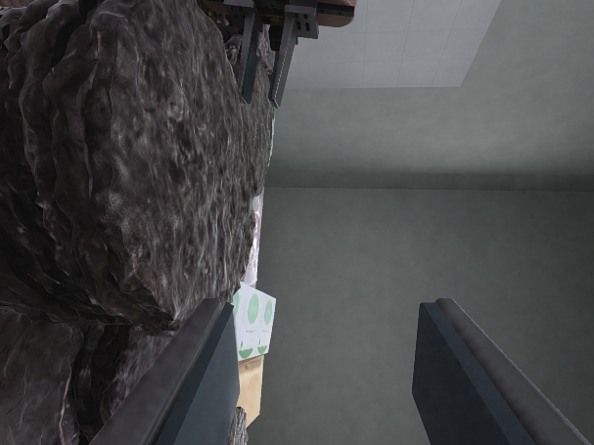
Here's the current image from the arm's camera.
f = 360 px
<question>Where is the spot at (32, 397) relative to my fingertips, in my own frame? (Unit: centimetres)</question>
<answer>Left: 23.9cm, down: 17.5cm, forward: 19.1cm</answer>
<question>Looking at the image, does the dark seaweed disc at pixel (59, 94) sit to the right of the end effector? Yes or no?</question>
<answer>No</answer>
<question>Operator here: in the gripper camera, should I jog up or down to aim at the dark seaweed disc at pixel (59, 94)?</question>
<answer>Up</answer>
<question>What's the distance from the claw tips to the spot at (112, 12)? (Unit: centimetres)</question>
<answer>15.6cm</answer>
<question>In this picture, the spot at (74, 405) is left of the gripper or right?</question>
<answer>Left</answer>
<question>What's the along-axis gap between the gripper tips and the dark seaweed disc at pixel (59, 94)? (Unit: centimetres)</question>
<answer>7.3cm</answer>
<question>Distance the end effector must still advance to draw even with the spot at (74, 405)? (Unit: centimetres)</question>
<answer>22.9cm</answer>
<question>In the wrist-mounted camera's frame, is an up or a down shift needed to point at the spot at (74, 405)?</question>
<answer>Down</answer>
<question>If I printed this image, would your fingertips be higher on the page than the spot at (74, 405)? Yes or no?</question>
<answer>Yes</answer>
